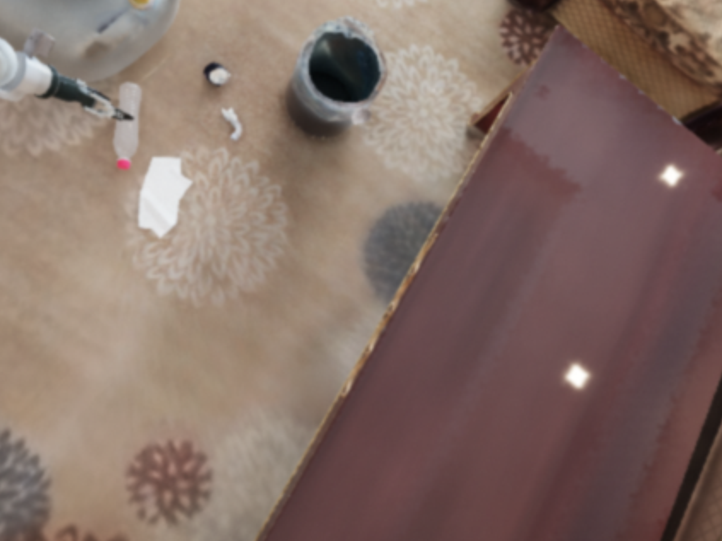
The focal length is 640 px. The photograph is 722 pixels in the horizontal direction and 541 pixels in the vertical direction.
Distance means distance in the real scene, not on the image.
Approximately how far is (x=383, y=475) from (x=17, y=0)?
1.336 metres

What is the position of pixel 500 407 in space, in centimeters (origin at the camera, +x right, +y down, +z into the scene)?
(31.3, 30.5, 142.3)

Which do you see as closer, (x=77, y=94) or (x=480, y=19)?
(x=77, y=94)

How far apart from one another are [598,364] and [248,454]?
94.2 centimetres

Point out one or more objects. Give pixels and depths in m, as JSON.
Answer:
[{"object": "white paper sheet", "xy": [157, 205], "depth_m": 1.759}, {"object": "black trash bin", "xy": [304, 113], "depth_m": 1.789}, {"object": "translucent plastic bottle", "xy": [125, 145], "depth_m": 1.705}]

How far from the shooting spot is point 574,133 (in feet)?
5.195

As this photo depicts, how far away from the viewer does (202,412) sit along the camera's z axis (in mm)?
1728

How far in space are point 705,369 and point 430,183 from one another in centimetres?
94.1

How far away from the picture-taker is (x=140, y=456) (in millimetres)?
1671

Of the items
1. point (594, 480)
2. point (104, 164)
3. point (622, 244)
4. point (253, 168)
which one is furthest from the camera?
point (253, 168)

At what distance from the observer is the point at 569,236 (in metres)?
1.537

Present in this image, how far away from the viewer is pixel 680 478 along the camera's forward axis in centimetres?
153.5

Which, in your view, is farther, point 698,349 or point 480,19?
point 480,19

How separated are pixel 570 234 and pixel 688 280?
367mm

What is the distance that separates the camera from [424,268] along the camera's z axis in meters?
1.414

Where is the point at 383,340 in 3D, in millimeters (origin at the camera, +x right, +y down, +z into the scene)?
(48, 149, 1364)

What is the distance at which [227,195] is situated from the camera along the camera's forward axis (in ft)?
5.988

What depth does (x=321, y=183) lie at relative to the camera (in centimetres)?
191.1
